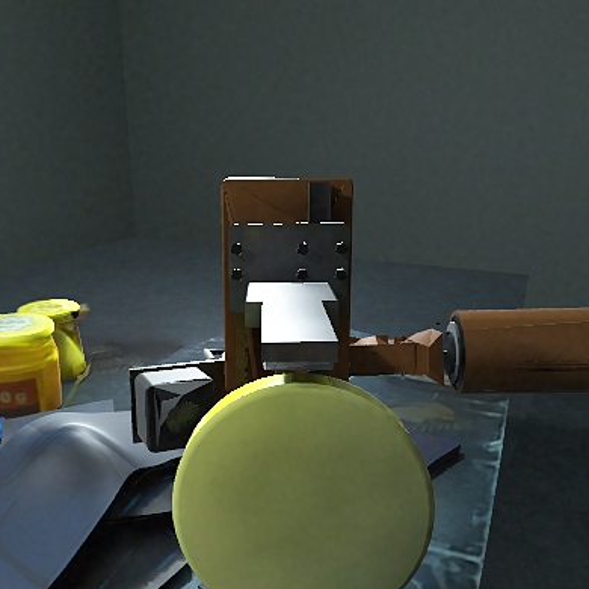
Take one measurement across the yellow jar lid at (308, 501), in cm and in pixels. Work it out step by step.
Physical size: about 5.8 cm
Edges: (172, 501), (434, 501)
Size in the image = 434 - 172 = 262 px
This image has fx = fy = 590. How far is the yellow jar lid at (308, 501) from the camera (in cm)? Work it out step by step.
Depth = focal length * physical size / size in the image = 590 * 5.8 / 262 = 13.1 cm
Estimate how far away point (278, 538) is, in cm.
13.2
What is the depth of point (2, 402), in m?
0.574
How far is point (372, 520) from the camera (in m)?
0.131
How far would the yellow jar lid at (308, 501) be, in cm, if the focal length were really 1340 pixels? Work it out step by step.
Depth = focal length * physical size / size in the image = 1340 * 5.8 / 262 = 29.7 cm
